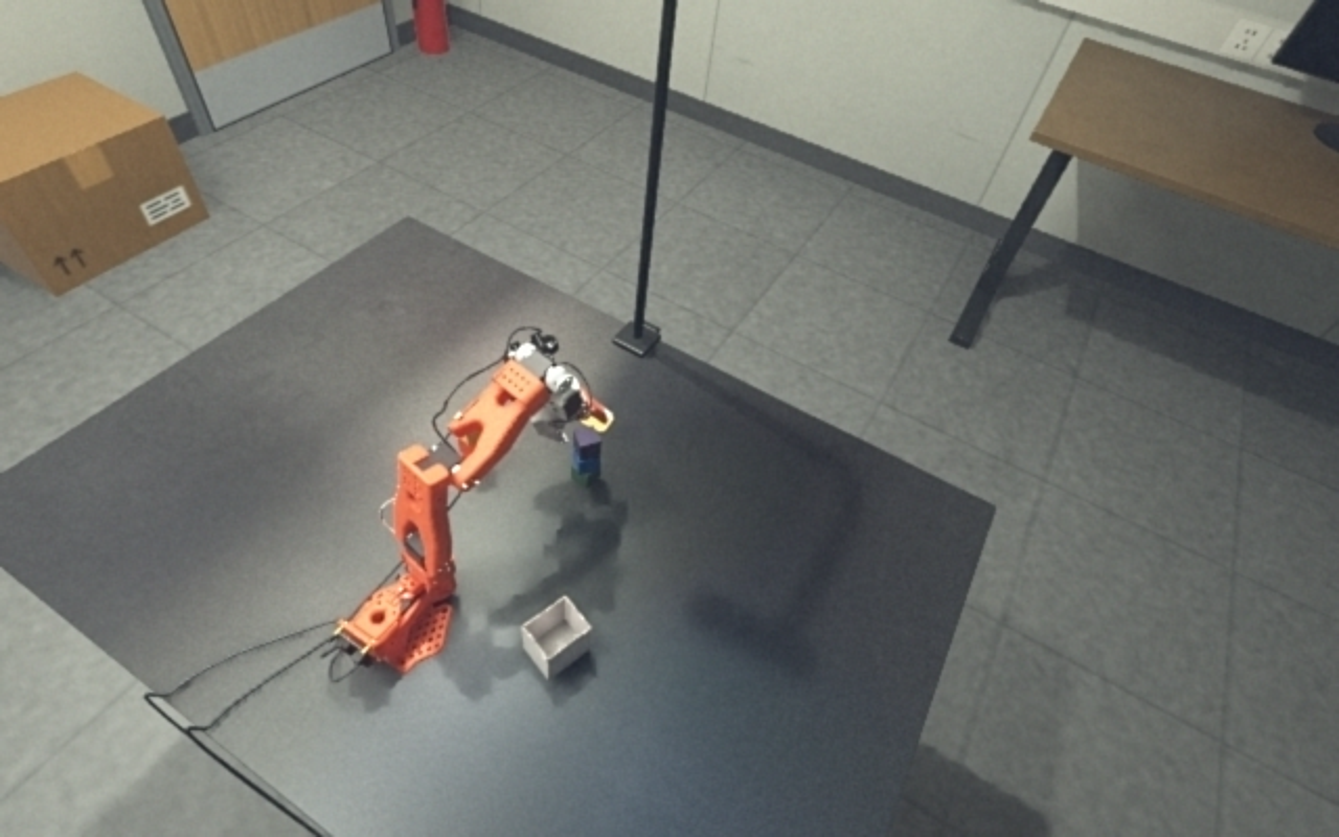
Ignore everything else; how wide is the white open box? (Unit: centimetres) No need to be exact. Answer: 7 cm
Compute the depth of the white open box in camera coordinates. (Unit: centimetres) No need to be exact. Answer: 82 cm
